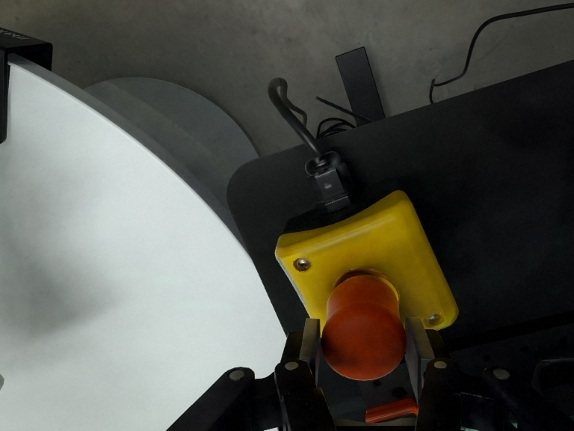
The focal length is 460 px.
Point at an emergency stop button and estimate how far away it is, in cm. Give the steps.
Pixel: (356, 324)
Edge pixels: (363, 276), (363, 380)
Size in pixels = 380 - 276 = 104 px
Actual size: about 4.6 cm
Distance = focal length * actual size / size in pixels = 460 * 4.6 / 104 = 20.3 cm
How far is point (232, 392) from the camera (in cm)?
15.0
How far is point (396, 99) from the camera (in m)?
1.088
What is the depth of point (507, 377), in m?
0.157
